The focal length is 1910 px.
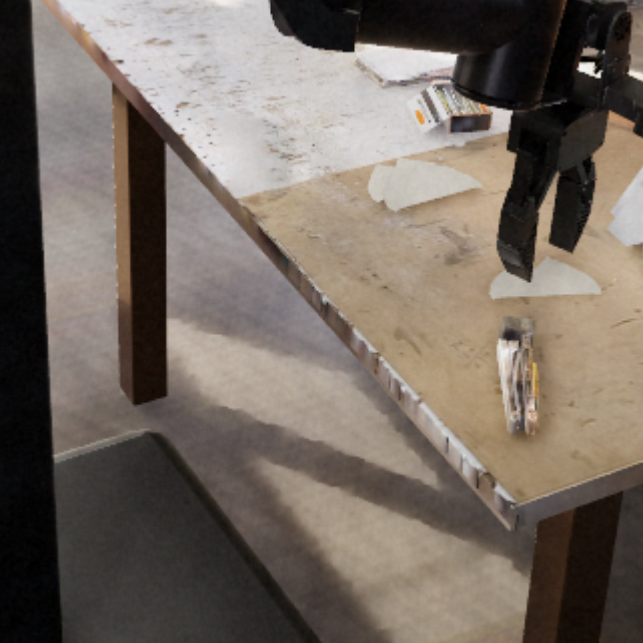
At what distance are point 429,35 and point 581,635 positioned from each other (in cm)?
66.6

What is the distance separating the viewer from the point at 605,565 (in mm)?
1812

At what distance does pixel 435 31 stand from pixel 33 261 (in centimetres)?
50.3

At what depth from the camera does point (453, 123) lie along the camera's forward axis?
1.972 metres

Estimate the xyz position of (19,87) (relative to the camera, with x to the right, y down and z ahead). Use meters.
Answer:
(-0.264, -0.205, 1.684)

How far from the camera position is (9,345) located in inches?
72.23

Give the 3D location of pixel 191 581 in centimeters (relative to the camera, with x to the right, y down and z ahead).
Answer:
(-14.9, 29.9, 223.7)

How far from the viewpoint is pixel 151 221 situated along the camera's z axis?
2658mm

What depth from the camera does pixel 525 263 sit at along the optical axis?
1706mm

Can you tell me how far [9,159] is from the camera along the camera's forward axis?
1.720 metres

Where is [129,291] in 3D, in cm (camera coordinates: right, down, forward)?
(-27.0, -4.3, 271.8)

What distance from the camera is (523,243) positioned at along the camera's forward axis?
1.687 m

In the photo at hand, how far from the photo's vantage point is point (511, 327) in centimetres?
166.6

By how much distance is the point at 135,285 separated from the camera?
2707mm
